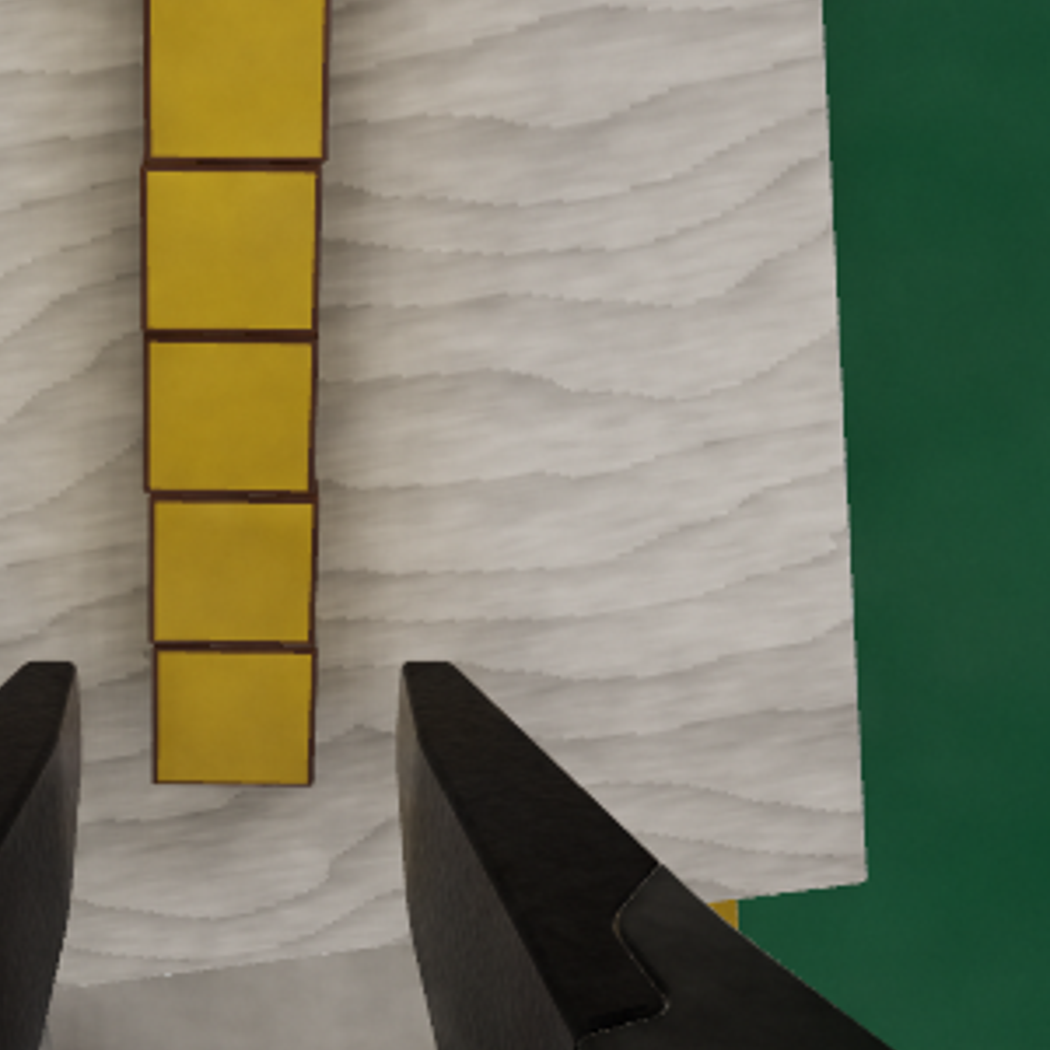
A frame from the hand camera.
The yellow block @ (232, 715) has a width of 1.4cm.
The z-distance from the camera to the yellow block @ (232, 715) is 16.2cm.
